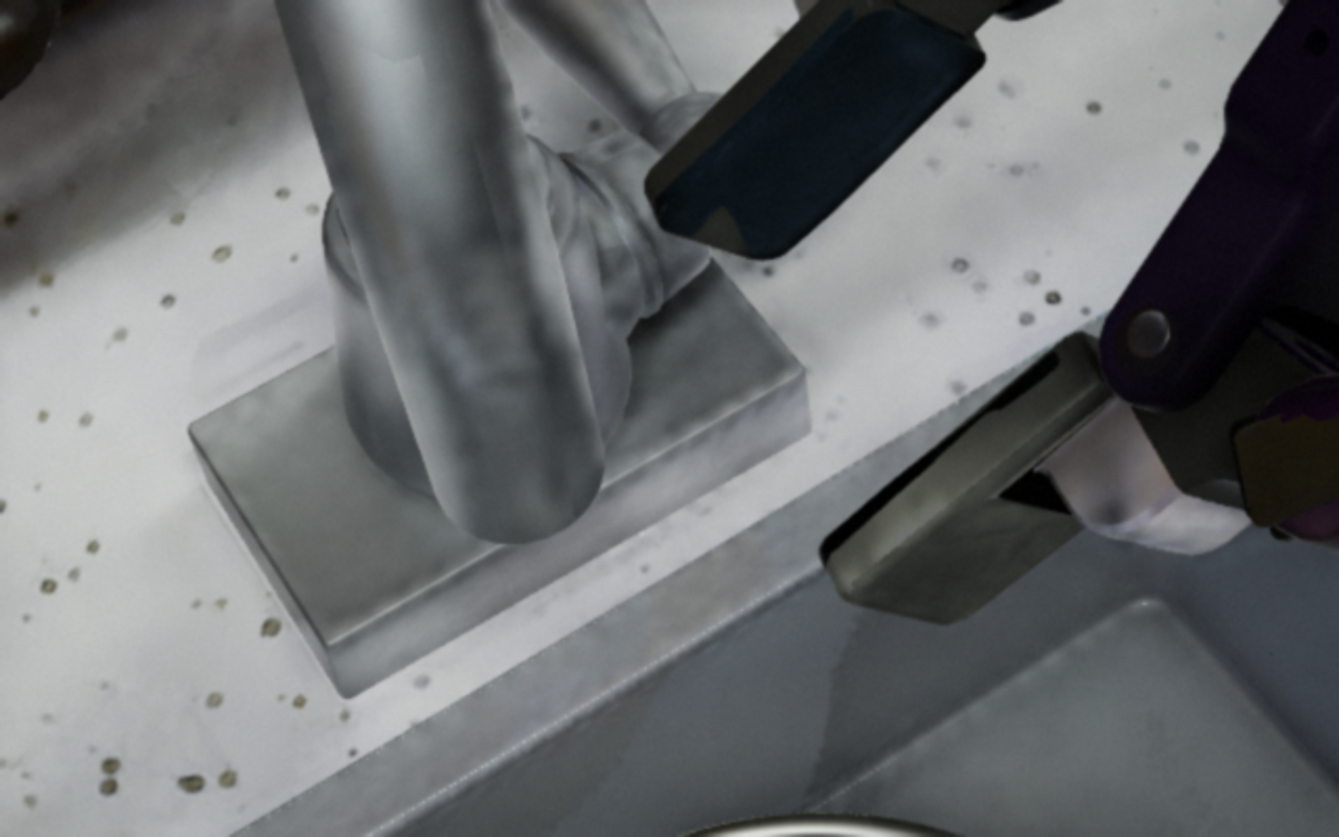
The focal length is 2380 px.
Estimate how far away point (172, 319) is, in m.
0.424
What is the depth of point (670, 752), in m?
0.398
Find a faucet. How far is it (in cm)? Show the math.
Location: (459, 195)
Endpoints: (362, 284), (550, 226)
Size in the image = √((550 - 362)² + (284 - 226)²) = 197 px
Physical size ≈ 1.9 cm
Distance = focal length · physical size / size in the image = 2380 · 1.9 / 197 = 23.0 cm
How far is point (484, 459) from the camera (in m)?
0.241
